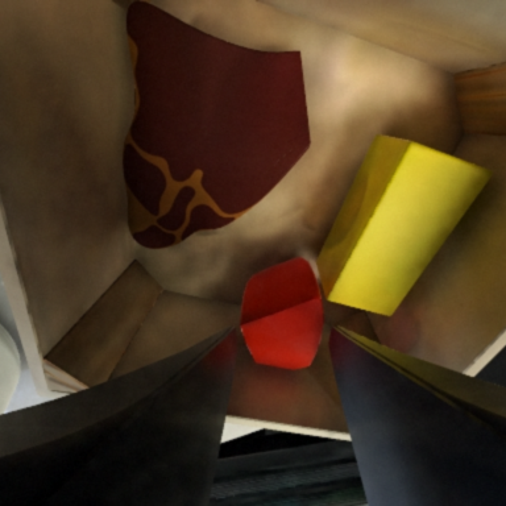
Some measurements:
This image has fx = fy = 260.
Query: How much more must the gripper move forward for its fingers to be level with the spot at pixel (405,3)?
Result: Around 15 millimeters forward.
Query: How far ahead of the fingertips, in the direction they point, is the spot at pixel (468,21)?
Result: That'd be 12 millimeters.
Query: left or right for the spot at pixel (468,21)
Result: For the spot at pixel (468,21), it's right.
